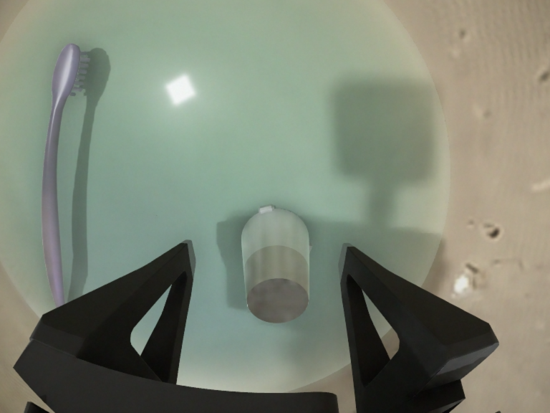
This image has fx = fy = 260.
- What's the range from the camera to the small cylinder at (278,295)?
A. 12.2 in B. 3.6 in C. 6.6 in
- B
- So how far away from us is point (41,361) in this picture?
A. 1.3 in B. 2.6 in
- A
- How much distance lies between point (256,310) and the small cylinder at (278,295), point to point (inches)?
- 0.5 in.
